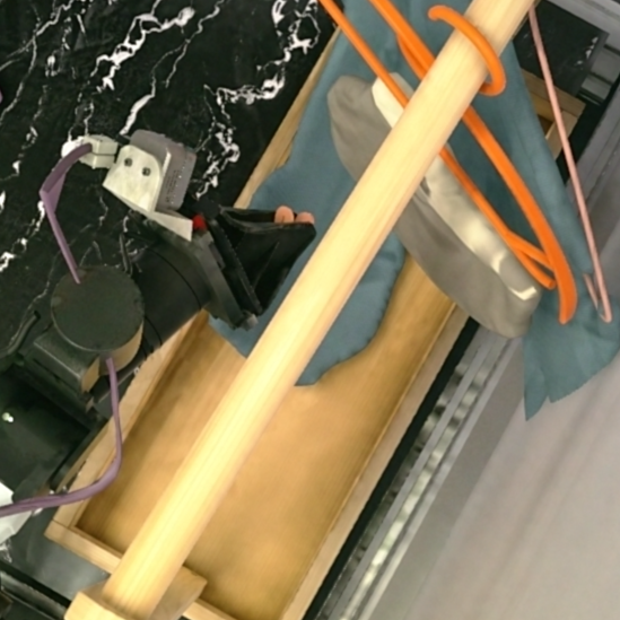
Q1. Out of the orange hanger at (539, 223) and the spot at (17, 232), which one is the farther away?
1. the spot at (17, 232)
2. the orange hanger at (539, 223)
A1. 1

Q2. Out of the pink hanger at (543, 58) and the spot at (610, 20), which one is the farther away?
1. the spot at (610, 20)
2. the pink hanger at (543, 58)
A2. 1

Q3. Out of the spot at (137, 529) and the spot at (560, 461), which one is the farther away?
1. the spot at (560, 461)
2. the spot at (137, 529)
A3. 2

